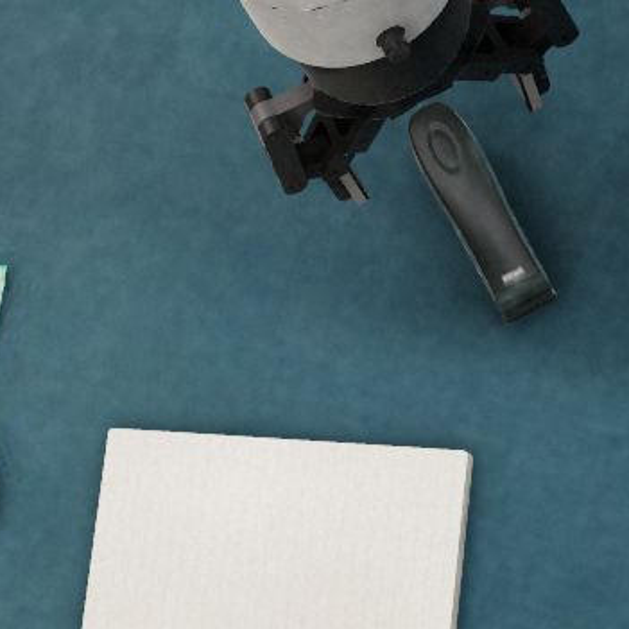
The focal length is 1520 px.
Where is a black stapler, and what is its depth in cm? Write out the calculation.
Location: (484, 221)
Endpoints: (423, 105), (530, 313)
Apparent size = √((530 − 423)² + (313 − 105)²) = 234 px
True size ≈ 12.5 cm
Distance from the camera = focal length × true size / apparent size = 1520 × 12.5 / 234 = 81.2 cm
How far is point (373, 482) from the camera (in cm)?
81.8
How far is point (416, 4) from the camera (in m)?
0.566
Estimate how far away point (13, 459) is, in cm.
92.3
